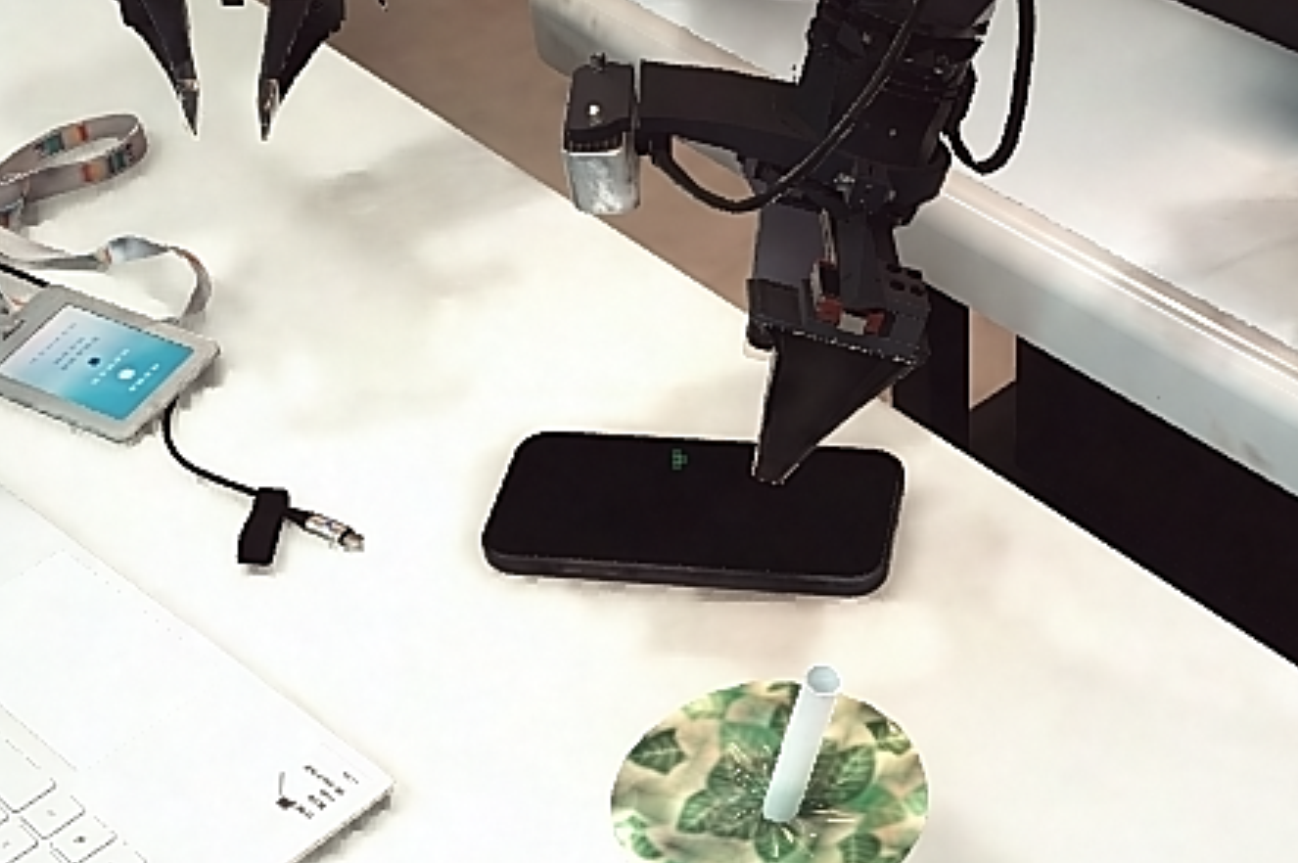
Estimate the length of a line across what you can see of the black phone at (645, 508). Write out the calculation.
True size ≈ 16.5 cm
Opposite edges: (496, 499), (898, 525)
Size in the image = √((898 - 496)² + (525 - 499)²) = 403 px
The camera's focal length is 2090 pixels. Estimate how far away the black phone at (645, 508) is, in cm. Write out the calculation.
Distance from the camera = focal length × true size / size in the image = 2090 × 16.5 / 403 = 85.6 cm
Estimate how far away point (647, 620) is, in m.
0.813
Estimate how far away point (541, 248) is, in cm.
100.7
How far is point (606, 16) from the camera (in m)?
1.171
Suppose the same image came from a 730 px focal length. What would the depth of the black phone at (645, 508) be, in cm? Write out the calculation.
Distance from the camera = focal length × true size / size in the image = 730 × 16.5 / 403 = 29.9 cm
